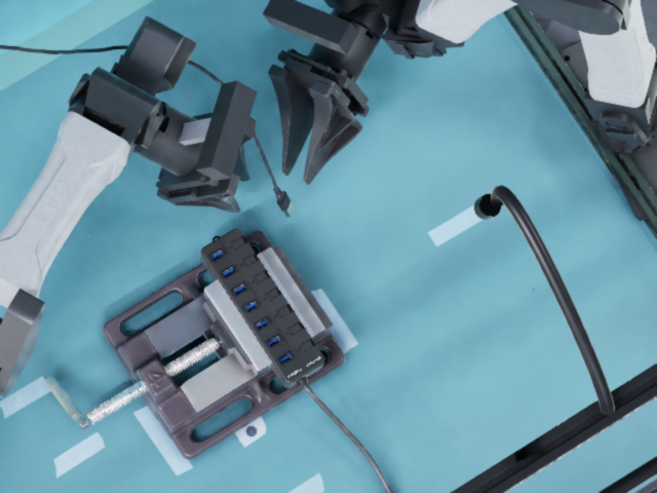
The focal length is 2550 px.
real distance the black usb hub at (219,261) to the point at (20,64)	0.31 m
the grey vise at (223,331) depth (from camera)	2.54 m
depth to the black usb hub at (219,261)	2.55 m
which farther the point at (383,139) or the point at (39,262)	the point at (383,139)
